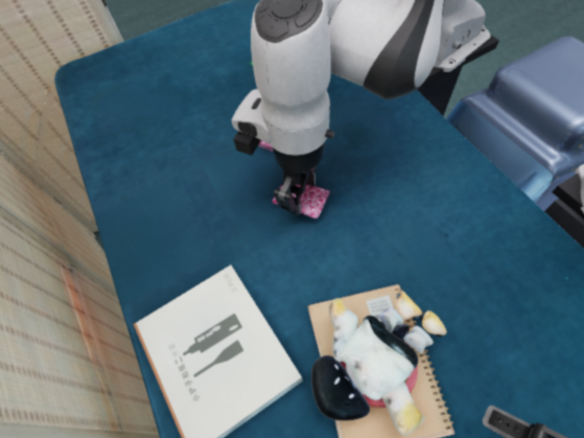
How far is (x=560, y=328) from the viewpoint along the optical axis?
559mm

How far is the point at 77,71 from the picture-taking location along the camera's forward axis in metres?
0.934

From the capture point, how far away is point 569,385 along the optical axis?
1.709 ft

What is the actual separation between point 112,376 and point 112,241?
0.906ft

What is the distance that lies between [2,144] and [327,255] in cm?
106.6

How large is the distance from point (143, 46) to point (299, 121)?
0.714 metres

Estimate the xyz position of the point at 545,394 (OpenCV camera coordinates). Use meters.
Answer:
(0.342, 0.237, 0.517)

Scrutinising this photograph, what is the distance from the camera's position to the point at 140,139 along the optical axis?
0.804 metres

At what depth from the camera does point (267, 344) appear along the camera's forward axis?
1.750 feet

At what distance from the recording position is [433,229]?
653 millimetres

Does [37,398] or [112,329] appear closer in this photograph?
[37,398]

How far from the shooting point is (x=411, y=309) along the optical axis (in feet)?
1.643

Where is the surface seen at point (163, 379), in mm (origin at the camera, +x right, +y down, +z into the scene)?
(-179, 224, 517)

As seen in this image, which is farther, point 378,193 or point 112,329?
point 112,329

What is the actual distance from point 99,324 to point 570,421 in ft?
2.820

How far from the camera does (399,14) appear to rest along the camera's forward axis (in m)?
0.398

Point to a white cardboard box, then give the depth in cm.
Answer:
(201, 362), 52.6 cm

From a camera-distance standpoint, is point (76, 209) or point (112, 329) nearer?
point (112, 329)
